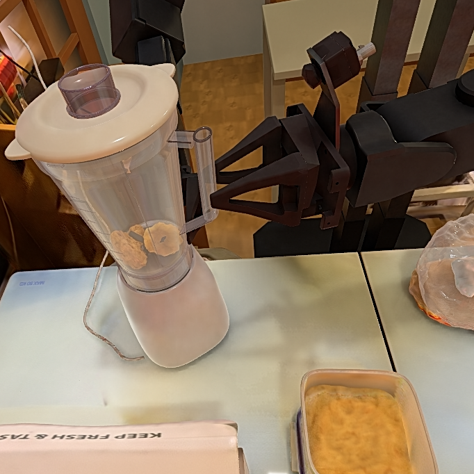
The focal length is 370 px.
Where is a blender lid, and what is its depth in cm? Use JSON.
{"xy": [78, 144], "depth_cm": 26.8}
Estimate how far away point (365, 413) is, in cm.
39.4
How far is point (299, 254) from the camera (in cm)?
134.1
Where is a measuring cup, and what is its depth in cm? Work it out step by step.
Position in the image: (81, 87)
Edge pixels: (64, 100), (113, 82)
Apparent span = √((113 − 64)² + (100 − 82)²) = 52 px
Physical span ≈ 4.1 cm
Depth = focal length × physical span ÷ apparent span = 370 × 4.1 ÷ 52 = 29.2 cm
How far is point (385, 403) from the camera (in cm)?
39.4
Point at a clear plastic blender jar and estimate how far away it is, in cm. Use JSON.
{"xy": [141, 178], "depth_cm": 30.4}
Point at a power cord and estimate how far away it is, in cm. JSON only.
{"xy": [87, 327], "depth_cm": 61.4}
